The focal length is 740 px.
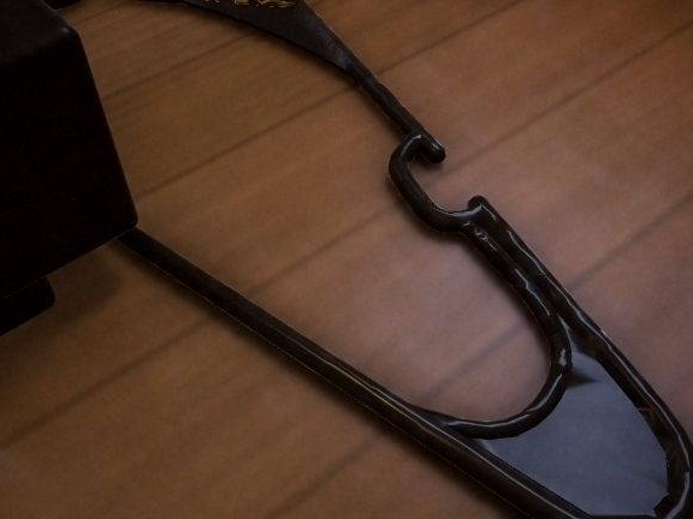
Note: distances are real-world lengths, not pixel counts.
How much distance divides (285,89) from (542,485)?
0.172 metres

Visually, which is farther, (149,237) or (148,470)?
(149,237)

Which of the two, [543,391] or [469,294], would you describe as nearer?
[543,391]

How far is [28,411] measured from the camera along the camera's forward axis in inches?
7.36

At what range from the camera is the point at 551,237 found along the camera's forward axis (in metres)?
0.225

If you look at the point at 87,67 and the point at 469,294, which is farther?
the point at 469,294

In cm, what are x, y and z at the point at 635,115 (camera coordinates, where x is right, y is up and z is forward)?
(10.1, 5.0, 26.2)

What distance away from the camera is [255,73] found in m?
0.284

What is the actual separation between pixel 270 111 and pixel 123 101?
57 mm

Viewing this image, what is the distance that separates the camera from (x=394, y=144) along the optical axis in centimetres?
25.4

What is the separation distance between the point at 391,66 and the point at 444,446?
0.534 ft

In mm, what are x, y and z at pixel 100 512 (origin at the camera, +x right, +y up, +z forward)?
(-57, -59, 169)

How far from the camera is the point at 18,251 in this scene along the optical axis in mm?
185

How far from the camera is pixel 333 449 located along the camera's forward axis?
179mm

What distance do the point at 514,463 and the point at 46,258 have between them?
0.424 feet

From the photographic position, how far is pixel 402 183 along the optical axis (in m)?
0.233

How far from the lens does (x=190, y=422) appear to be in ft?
0.606

